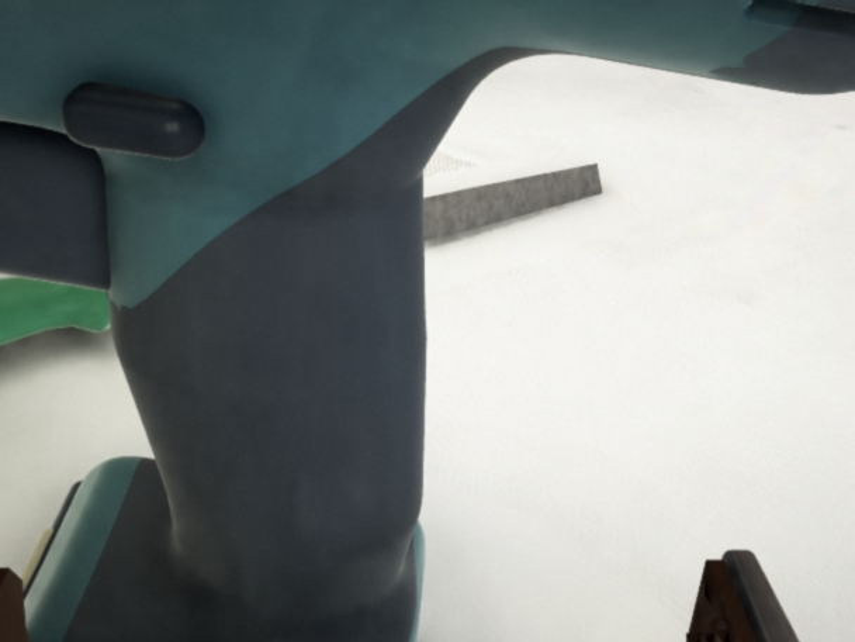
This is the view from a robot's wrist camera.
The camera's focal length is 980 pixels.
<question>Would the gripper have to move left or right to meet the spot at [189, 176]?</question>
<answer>left</answer>
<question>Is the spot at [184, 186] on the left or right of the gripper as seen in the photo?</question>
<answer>left</answer>
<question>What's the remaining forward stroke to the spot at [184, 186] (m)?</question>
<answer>0.016</answer>
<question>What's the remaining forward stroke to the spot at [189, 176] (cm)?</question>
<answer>1.6</answer>
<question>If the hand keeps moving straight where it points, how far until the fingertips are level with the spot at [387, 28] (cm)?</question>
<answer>0.8</answer>
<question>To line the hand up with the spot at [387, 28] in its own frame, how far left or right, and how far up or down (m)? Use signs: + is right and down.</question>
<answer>0.004, -0.074</answer>
